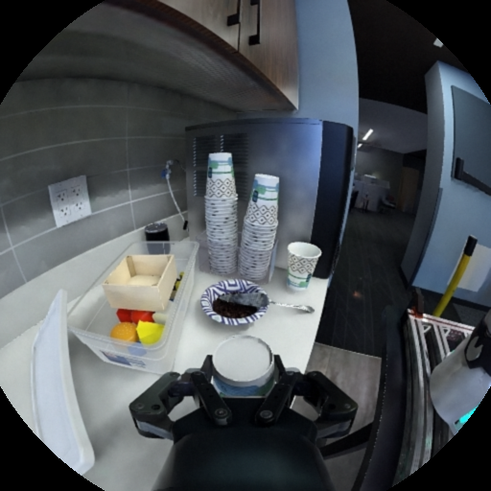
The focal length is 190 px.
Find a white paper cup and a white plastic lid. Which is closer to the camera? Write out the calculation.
White paper cup: at (309, 258), depth ≈ 43.6 cm
White plastic lid: at (58, 363), depth ≈ 13.0 cm
Compare the depths: 13.0 < 43.6
Answer: white plastic lid
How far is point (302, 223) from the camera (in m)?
0.52
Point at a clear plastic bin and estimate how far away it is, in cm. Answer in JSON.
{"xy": [92, 314], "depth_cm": 27.8}
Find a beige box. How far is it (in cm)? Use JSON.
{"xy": [129, 290], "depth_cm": 31.9}
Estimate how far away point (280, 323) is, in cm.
39.9
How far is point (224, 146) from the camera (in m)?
0.54
